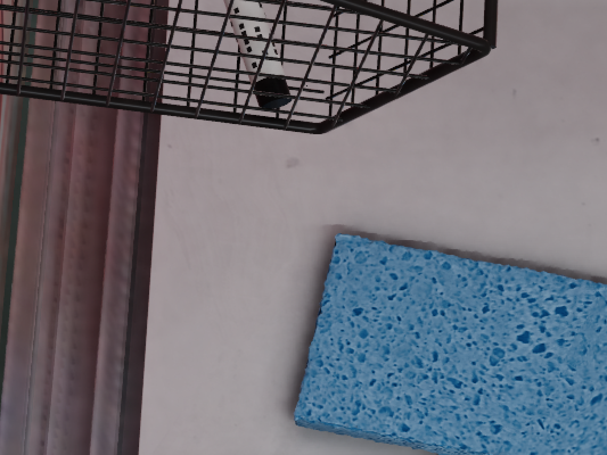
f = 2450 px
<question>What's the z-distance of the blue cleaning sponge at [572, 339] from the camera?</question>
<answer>919 millimeters.</answer>
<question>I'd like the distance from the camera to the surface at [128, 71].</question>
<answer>991 millimeters.</answer>
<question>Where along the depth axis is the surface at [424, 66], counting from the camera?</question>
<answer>968 millimeters.</answer>
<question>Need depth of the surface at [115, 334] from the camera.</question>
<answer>959 millimeters.</answer>
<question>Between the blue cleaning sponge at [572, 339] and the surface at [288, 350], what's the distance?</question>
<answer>108 millimeters.</answer>
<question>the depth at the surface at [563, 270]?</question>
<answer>943 millimeters.</answer>
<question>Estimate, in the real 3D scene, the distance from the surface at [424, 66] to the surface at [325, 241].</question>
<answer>82 millimeters.</answer>
